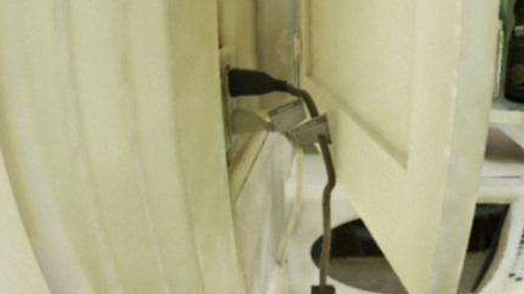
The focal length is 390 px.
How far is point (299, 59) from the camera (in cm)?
52.3
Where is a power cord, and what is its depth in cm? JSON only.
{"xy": [328, 228], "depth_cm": 38.8}
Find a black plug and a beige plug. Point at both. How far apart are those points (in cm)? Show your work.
Black plug: pixel (250, 87), depth ≈ 36.2 cm
Beige plug: pixel (245, 119), depth ≈ 37.4 cm
Offset in the image plane ≈ 3.1 cm
Depth offset = 37.4 − 36.2 = 1.2 cm
Total distance = √(offset in the image plane² + depth offset²) = √(3.1² + 1.2²) = 3.3 cm
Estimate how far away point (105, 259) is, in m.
0.22
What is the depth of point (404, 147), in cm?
24.2
